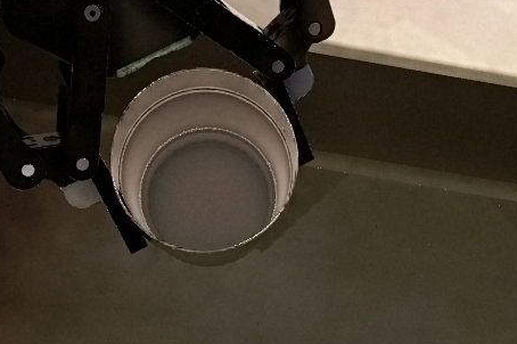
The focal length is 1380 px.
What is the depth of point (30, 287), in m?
0.84
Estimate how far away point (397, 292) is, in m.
0.85
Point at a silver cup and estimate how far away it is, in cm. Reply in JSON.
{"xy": [235, 170], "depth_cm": 58.2}
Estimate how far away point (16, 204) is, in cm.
84.2
